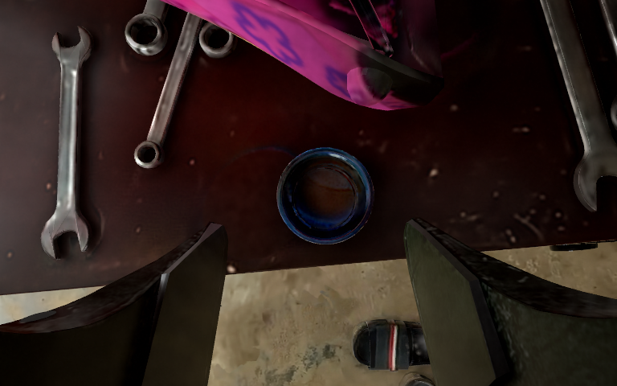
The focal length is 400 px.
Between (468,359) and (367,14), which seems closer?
(468,359)

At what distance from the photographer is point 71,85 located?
0.20m

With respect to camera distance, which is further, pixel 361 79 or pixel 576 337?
pixel 361 79

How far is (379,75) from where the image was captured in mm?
129

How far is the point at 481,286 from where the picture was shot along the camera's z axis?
0.09 metres

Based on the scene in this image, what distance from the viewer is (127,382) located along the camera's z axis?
0.08 metres

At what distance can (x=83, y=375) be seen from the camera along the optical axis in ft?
0.21

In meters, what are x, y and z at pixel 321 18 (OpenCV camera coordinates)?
(0.006, -0.073, 0.169)

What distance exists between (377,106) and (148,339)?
11.8cm

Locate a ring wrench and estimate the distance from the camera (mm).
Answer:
(173, 87), 194 mm

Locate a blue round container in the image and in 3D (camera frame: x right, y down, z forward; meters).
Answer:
[327,208], at (0.009, 0.007, 0.187)

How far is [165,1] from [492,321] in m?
0.14

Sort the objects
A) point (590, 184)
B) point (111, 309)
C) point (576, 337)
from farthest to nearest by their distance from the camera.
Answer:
point (590, 184), point (111, 309), point (576, 337)

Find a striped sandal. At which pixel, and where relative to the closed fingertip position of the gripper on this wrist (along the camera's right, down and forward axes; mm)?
(404, 351), offset (204, 328, 715)

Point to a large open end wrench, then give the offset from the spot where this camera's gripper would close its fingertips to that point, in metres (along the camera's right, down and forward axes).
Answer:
[584, 108], offset (0.128, -0.048, 0.047)

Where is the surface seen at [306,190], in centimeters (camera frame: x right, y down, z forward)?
(-0.1, -0.1, 18.8)

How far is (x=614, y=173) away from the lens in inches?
7.29

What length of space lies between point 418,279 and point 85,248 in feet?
0.49

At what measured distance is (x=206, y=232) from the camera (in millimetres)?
130

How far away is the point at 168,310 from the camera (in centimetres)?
9.2
